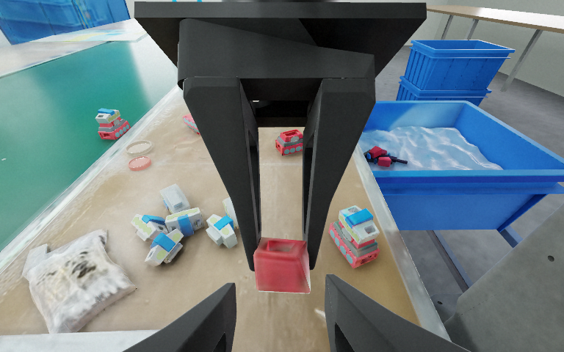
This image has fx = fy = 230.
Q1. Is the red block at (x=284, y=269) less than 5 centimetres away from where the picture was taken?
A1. no

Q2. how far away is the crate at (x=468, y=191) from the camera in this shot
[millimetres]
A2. Maybe 543 millimetres.

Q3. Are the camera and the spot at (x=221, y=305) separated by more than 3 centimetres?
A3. yes

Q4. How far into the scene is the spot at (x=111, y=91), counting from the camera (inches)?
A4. Maybe 25.0 inches.

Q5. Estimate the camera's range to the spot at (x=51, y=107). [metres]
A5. About 0.550 metres.

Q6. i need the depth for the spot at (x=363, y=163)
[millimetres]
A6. 366 millimetres.

